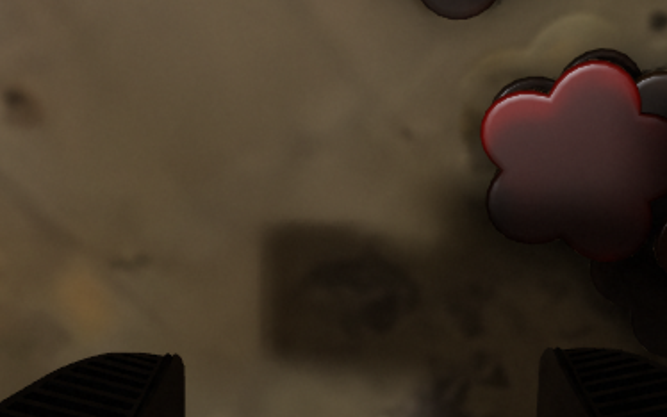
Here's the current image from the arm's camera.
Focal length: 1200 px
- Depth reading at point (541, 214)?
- ~9.4 inches
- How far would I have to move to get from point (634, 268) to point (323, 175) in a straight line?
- ~2.7 inches
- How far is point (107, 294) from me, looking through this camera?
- ~10.2 inches
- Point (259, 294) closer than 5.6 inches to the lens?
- no
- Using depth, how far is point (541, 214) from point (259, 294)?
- ~2.5 inches
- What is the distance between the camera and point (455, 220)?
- ~9.9 inches
